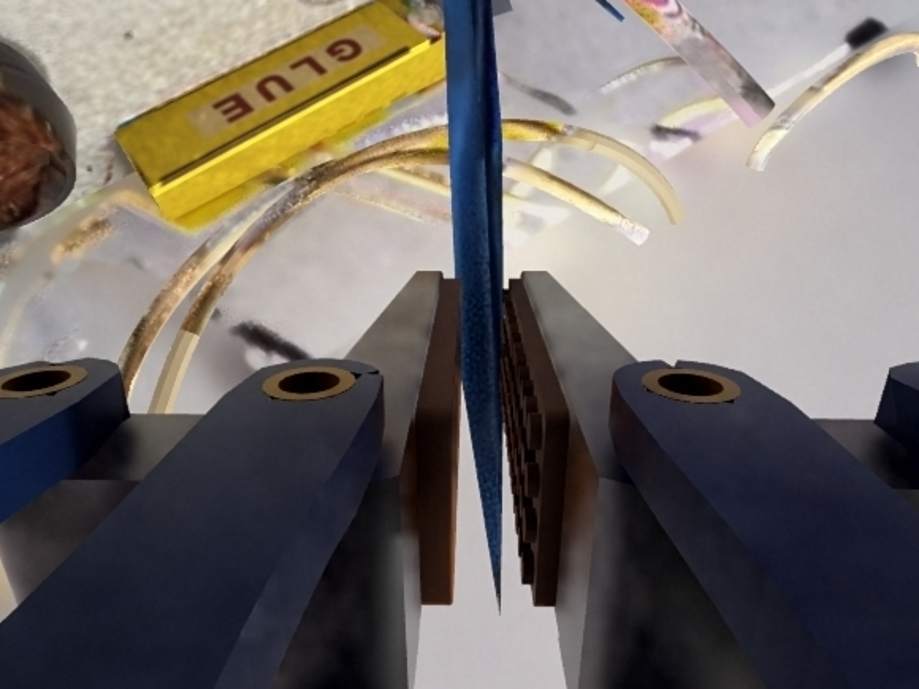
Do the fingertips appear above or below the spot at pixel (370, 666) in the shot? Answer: The fingertips appear above the spot at pixel (370, 666) in the shot.
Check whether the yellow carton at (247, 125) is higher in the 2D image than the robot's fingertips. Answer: Yes.
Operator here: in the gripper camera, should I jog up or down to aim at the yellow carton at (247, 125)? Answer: Up, as the camera sees it.
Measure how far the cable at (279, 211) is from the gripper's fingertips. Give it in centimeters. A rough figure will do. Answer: It measures 13 centimetres.
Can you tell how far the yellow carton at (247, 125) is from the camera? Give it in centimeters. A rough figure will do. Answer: 31 centimetres.
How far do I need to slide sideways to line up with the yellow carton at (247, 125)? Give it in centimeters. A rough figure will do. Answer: Roughly 12 centimetres to the left.
